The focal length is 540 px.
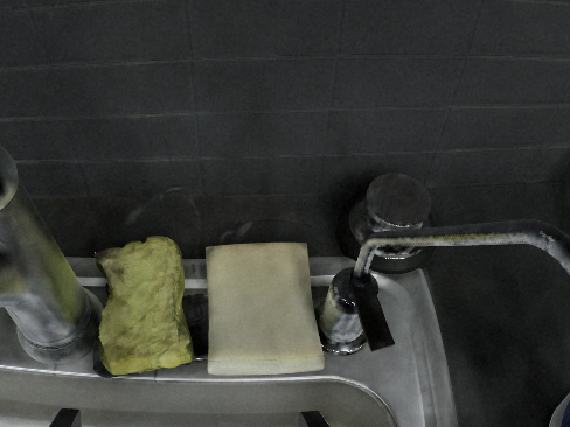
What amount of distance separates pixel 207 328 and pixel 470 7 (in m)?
0.279

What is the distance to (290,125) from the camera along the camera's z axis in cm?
39.0

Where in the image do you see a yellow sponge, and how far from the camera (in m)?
(155, 303), 0.360 m

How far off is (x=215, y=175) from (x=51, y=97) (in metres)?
0.144

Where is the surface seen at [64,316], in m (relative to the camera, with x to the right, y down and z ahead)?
(-0.136, 0.068, 0.316)

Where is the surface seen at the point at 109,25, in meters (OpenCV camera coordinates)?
(-0.106, -0.116, 0.303)

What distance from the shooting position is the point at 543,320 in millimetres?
396

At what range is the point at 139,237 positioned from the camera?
0.418 meters

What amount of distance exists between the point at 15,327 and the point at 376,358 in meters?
0.261

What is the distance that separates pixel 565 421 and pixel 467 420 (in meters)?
0.070

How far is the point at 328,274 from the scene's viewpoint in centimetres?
40.5

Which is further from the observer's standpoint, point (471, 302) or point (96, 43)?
point (471, 302)

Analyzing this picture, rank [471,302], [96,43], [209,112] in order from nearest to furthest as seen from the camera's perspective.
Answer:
[96,43], [209,112], [471,302]

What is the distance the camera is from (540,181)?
1.576 feet

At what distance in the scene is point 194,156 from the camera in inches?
16.06

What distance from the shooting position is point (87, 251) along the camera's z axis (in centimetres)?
40.6

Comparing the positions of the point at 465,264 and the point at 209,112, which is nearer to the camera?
the point at 209,112

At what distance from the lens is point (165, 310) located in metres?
0.354
